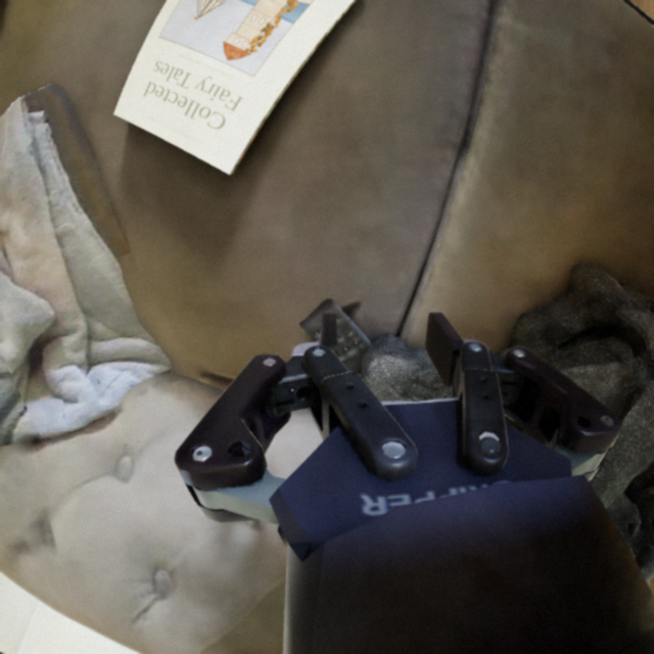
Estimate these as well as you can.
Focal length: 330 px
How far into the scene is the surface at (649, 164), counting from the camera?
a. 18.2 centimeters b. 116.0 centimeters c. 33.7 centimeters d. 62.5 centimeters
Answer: a. 18.2 centimeters
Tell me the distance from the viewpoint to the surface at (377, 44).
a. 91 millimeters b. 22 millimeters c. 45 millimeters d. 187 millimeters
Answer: d. 187 millimeters
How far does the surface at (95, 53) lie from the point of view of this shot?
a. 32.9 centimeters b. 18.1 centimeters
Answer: b. 18.1 centimeters
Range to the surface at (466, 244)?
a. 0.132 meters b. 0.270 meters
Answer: b. 0.270 meters
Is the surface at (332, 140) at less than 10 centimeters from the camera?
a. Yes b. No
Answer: b. No
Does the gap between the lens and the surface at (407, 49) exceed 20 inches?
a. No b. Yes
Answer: a. No
